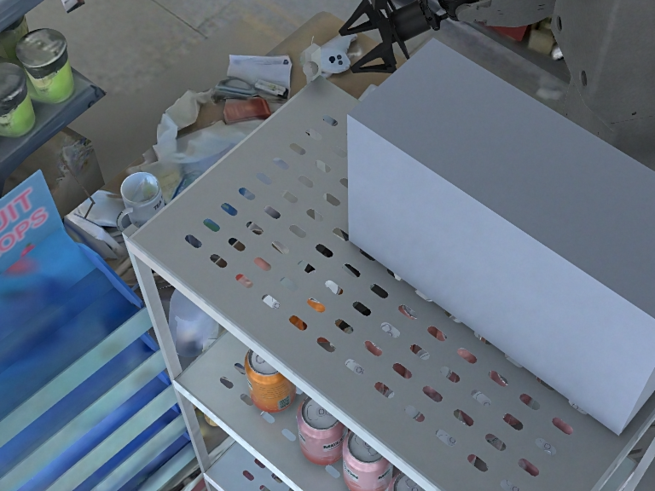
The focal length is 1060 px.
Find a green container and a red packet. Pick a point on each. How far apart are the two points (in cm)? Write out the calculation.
Green container: at (43, 60), depth ≈ 204.8 cm
Red packet: at (237, 111), depth ≈ 223.5 cm
Offset across the image ≈ 36.5 cm
Depth offset = 223.5 − 204.8 = 18.7 cm
Straight-line distance = √(offset across the image² + depth offset²) = √(36.5² + 18.7²) = 41.0 cm
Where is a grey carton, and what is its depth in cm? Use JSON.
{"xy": [435, 191], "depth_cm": 98.7}
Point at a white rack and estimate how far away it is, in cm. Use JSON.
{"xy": [274, 332], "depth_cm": 112.5}
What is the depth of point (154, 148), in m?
2.18
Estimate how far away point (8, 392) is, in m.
1.41
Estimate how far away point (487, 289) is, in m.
1.04
